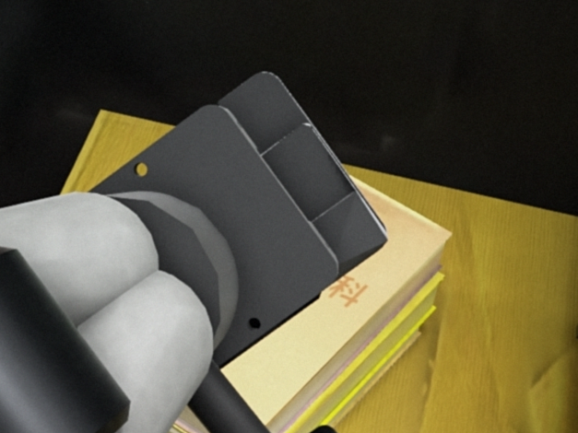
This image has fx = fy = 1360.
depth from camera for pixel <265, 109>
Approx. 43.3 centimeters.

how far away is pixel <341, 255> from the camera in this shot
Approx. 41.9 centimeters.

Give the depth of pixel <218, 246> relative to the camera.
Approx. 38.7 centimeters.

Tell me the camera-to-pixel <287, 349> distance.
Approx. 97.1 centimeters.

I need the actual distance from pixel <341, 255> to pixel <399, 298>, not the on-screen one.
Approx. 64.3 centimeters.

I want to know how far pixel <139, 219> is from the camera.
Approx. 35.6 centimeters.

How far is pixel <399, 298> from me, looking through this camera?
Approx. 105.6 centimeters.

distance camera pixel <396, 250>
Approx. 105.9 centimeters.

